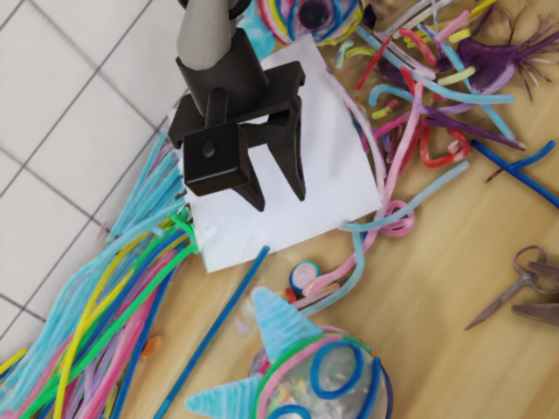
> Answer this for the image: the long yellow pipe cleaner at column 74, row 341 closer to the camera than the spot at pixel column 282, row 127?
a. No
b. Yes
a
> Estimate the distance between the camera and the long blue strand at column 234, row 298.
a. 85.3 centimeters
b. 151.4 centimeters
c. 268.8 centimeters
a
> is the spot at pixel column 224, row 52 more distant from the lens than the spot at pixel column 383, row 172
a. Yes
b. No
b
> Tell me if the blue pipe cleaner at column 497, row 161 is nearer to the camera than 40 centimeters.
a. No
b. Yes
a
